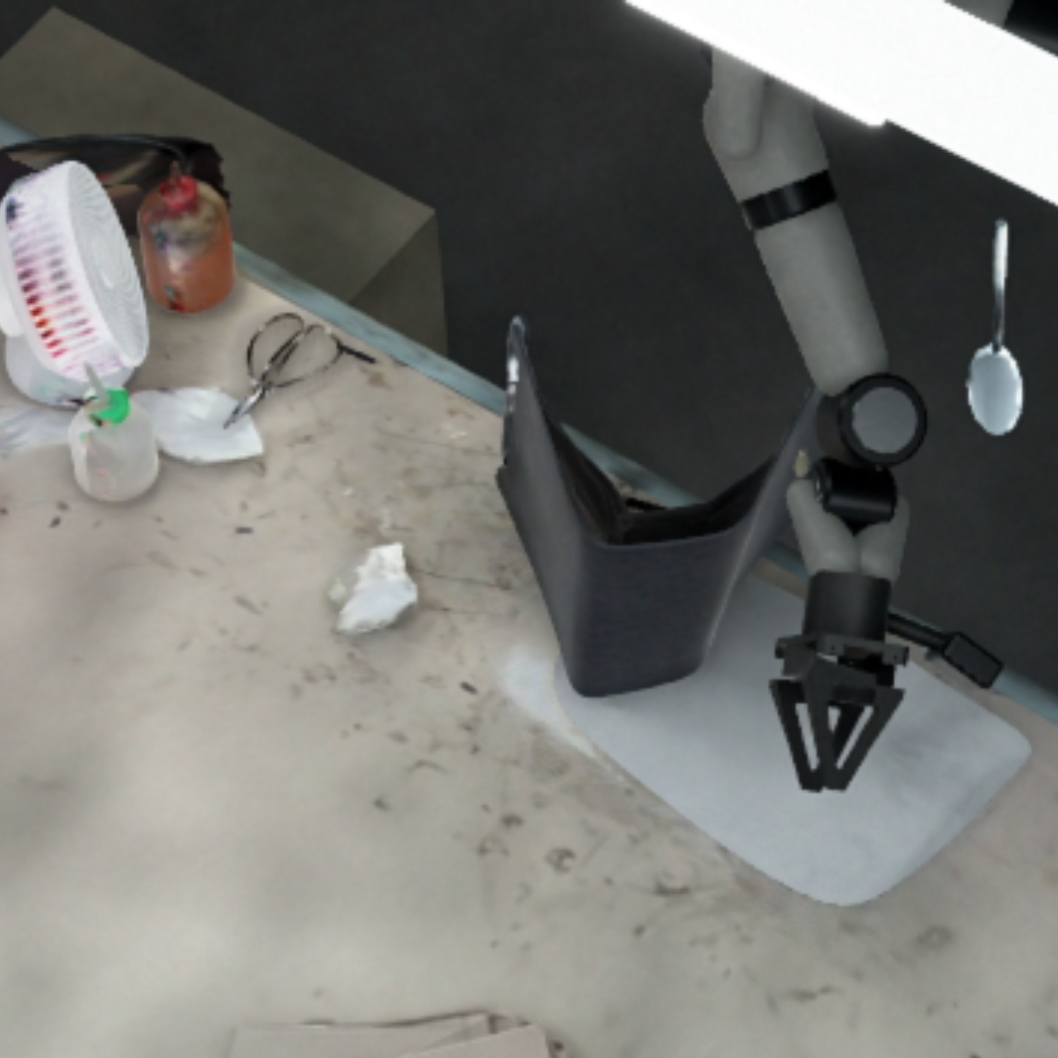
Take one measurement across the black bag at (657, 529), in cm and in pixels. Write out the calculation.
Actual span ~ 20.2 cm
Opposite edges: (501, 493), (762, 554)
Span in pixels = sqrt((762 - 501)**2 + (554 - 493)**2) = 268 px
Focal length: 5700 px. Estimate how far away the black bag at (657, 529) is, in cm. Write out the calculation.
Depth = focal length * actual span / span in pixels = 5700 * 20.2 / 268 = 429.6 cm
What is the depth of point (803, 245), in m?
3.828
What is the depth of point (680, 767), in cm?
416.5
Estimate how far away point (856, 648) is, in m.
3.814
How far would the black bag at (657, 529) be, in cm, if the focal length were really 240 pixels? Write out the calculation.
Depth = focal length * actual span / span in pixels = 240 * 20.2 / 268 = 18.1 cm
